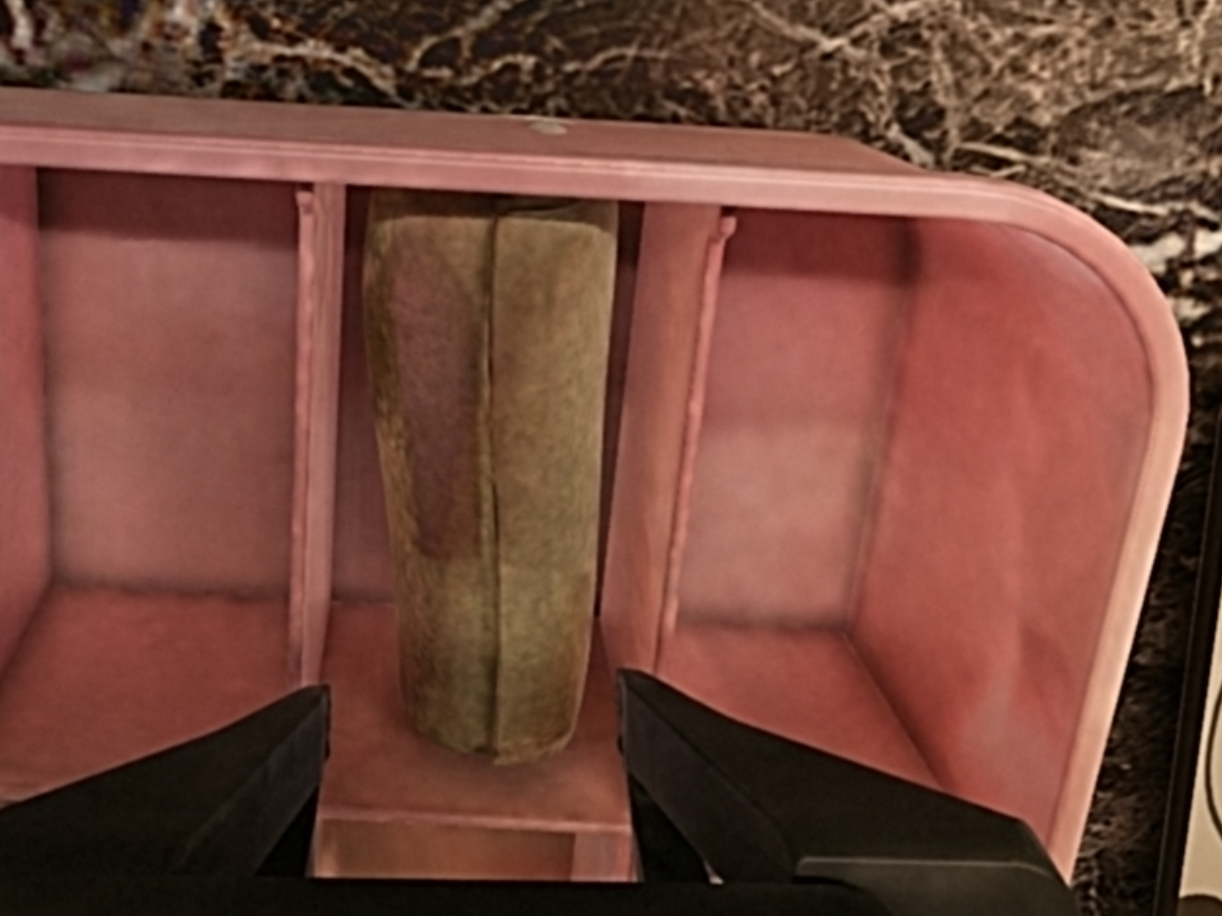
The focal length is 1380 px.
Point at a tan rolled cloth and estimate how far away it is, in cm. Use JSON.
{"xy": [490, 507], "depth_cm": 22.3}
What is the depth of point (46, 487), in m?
0.286
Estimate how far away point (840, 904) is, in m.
0.093
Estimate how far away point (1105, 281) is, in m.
0.183
